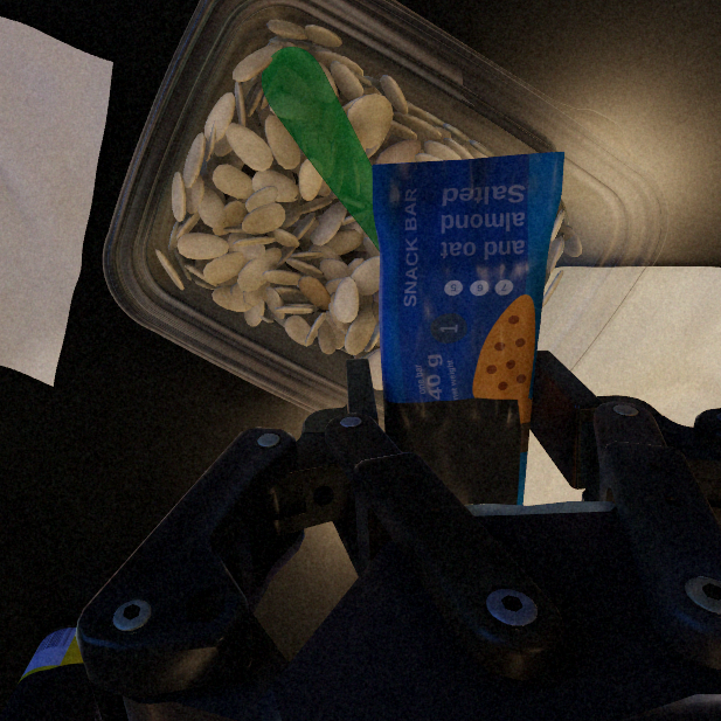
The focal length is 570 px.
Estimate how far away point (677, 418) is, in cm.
30.8
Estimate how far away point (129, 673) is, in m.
0.073
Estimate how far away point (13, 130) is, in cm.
25.5
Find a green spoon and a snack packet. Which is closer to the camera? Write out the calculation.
Green spoon: at (300, 110), depth: about 20.9 cm
Snack packet: at (458, 216), depth: about 14.1 cm
Depths: 14.1 < 20.9
Answer: snack packet
